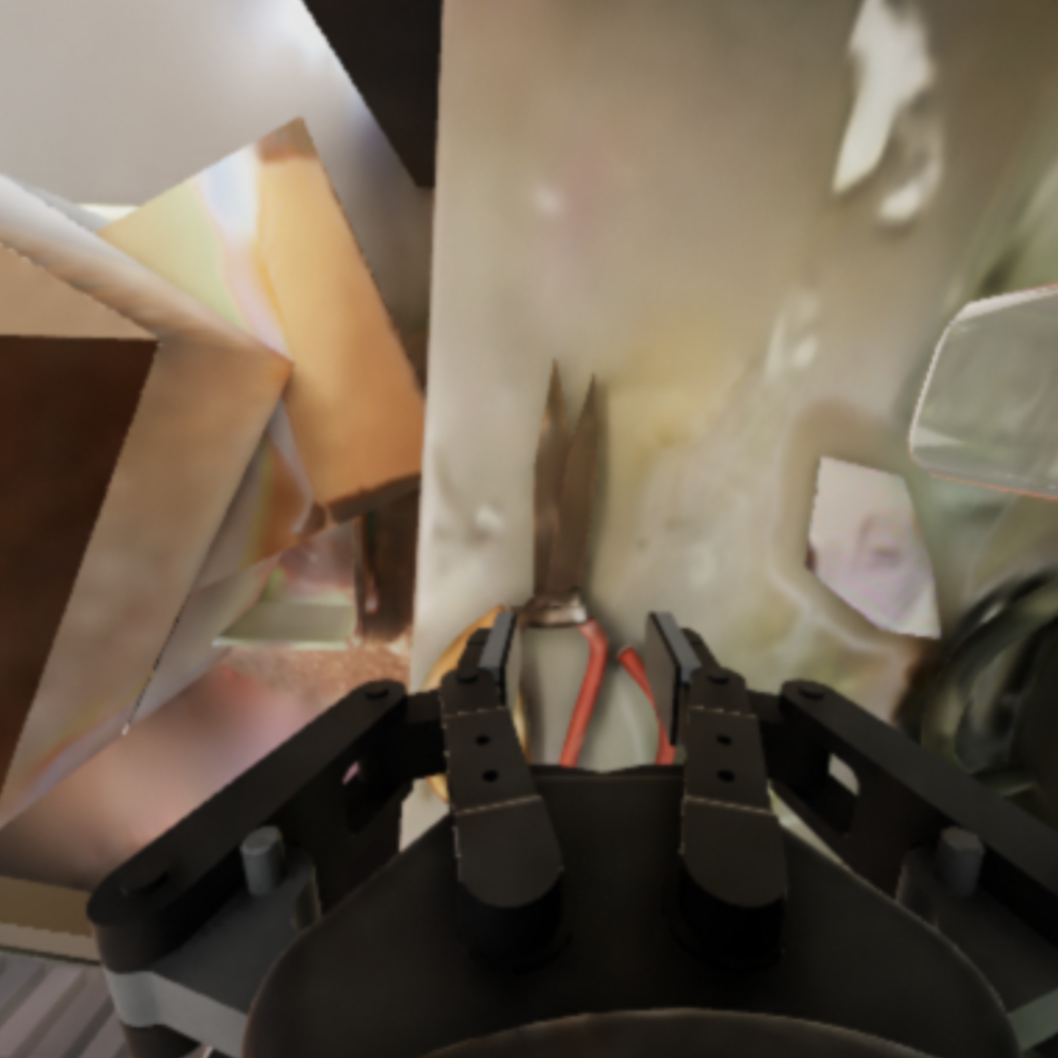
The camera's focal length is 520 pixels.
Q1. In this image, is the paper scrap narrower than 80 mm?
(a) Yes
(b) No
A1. (a)

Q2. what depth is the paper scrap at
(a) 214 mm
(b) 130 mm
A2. (a)

